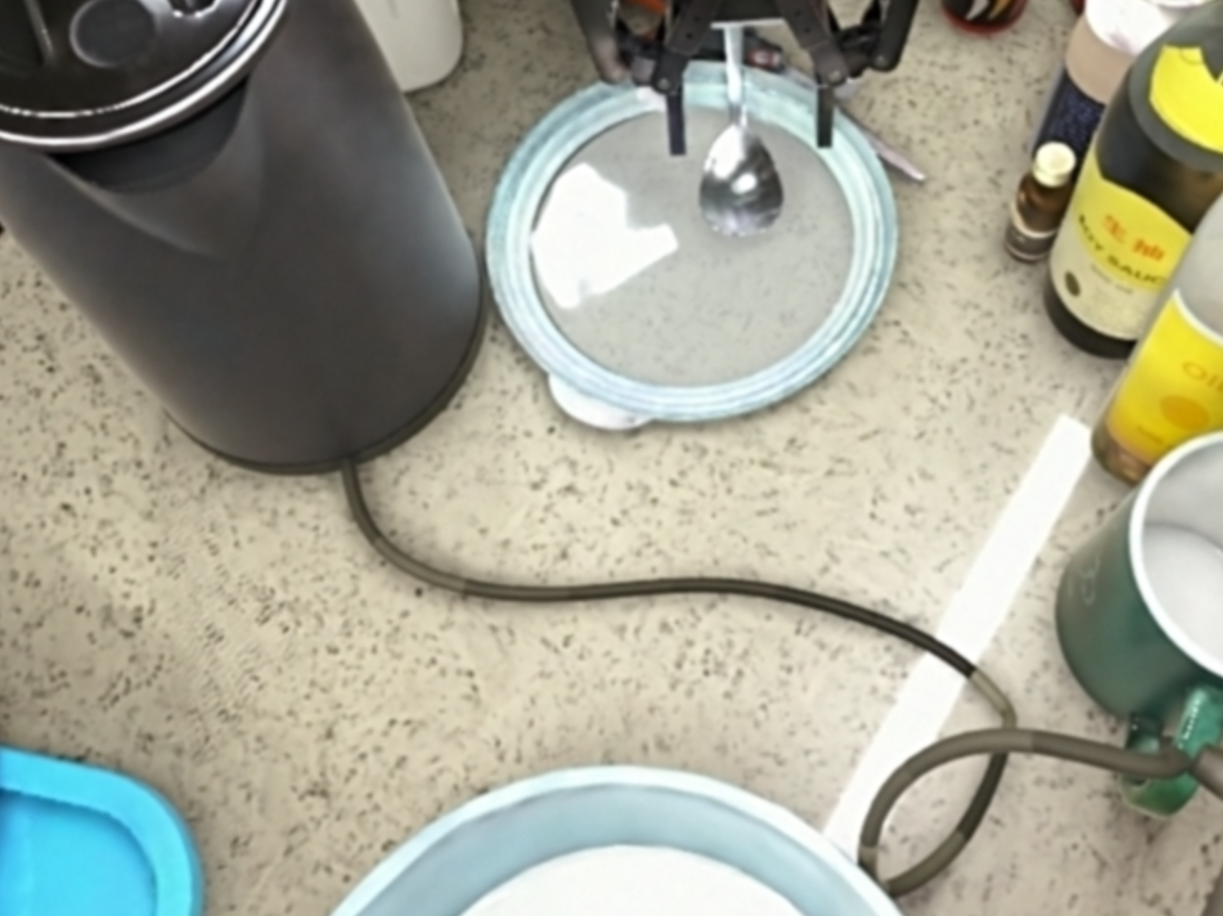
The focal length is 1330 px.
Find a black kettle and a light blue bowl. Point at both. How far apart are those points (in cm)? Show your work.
Black kettle: at (205, 198), depth ≈ 38.4 cm
Light blue bowl: at (526, 829), depth ≈ 44.3 cm
Offset in the image plane ≈ 22.3 cm
Depth offset = 44.3 - 38.4 = 5.9 cm
Straight-line distance = √(offset in the image plane² + depth offset²) = √(22.3² + 5.9²) = 23.1 cm
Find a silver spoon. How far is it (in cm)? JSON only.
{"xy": [727, 213], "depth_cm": 62.5}
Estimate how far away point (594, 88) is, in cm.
65.3
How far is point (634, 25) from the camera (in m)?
0.69
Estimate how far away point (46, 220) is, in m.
0.41
